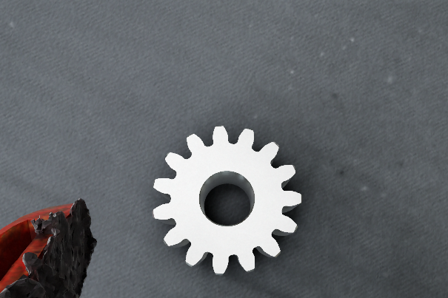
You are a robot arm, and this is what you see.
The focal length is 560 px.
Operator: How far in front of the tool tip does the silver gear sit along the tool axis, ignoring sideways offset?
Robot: Roughly 2.5in.
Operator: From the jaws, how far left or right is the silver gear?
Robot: Left by 0.3in.
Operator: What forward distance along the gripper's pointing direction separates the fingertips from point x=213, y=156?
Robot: Roughly 2.5in.
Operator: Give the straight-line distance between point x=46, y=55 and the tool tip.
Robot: Roughly 5.1in.
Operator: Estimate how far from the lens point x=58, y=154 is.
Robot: Roughly 7.2in.
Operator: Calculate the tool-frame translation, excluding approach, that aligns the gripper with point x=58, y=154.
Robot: Left by 2.7in; down by 0.6in.
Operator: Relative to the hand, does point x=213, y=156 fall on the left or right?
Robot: Left.
